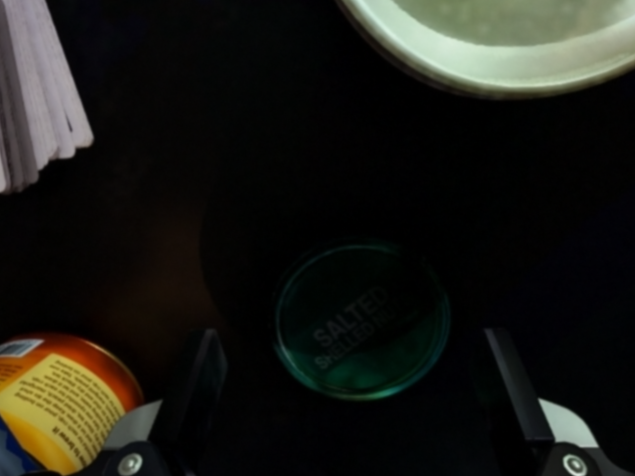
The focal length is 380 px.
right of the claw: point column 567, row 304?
yep
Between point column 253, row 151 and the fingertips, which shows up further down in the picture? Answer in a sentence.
In the picture, the fingertips appear further down.
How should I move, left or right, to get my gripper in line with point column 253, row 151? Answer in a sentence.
It's left for point column 253, row 151.
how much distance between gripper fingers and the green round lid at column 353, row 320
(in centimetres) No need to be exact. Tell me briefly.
Approximately 4 cm.
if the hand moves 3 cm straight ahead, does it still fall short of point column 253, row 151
yep
